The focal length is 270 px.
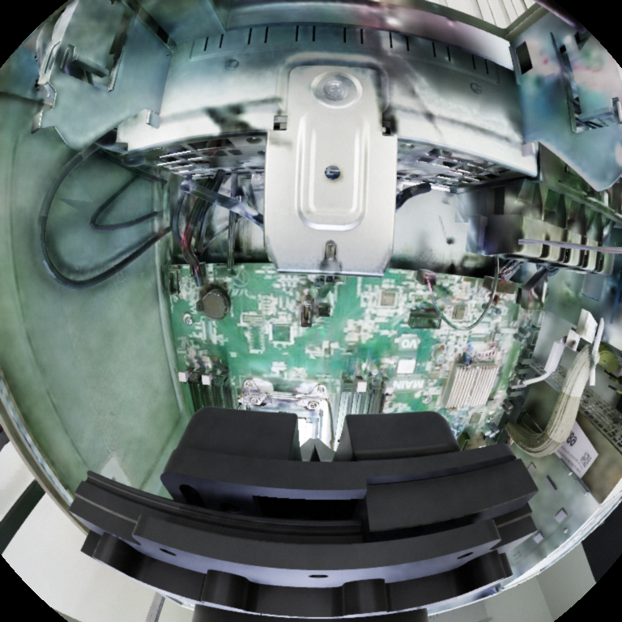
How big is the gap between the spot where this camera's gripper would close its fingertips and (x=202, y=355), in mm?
114

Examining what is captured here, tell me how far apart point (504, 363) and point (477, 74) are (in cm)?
22.3

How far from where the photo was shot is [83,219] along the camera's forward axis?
9.5 cm

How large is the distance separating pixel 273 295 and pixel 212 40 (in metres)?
0.16

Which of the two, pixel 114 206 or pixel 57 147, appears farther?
pixel 114 206

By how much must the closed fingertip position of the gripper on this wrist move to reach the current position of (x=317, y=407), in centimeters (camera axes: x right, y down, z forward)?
(0.4, -0.1, 6.0)

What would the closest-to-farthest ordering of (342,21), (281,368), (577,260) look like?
(342,21) < (577,260) < (281,368)

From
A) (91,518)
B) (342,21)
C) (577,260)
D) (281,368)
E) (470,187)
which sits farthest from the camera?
(281,368)

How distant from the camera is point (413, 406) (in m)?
0.21

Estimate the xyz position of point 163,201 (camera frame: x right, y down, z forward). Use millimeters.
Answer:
(-108, -80, 167)

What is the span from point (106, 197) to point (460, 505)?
0.18 metres

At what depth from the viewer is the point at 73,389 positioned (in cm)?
9.3

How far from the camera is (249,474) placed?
0.108 ft

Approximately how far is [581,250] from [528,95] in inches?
3.44

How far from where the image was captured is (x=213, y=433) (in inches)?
1.59

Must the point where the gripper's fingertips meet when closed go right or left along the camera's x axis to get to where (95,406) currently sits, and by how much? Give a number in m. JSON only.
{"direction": "left", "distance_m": 0.117}

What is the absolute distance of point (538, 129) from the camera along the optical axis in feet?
0.21

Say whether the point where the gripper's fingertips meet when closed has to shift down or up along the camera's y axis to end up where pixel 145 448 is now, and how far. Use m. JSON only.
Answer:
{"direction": "down", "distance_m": 0.019}

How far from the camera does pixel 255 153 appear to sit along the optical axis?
11.5 cm

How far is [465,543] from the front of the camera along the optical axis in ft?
0.07

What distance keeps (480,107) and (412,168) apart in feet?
0.19

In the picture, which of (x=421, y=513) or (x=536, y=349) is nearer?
(x=421, y=513)

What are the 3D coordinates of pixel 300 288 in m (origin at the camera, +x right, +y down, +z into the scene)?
(-0.007, -0.015, 0.185)

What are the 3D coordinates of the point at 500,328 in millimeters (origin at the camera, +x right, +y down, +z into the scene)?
(158, 15, 189)

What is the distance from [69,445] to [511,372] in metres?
0.33

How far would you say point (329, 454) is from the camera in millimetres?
96
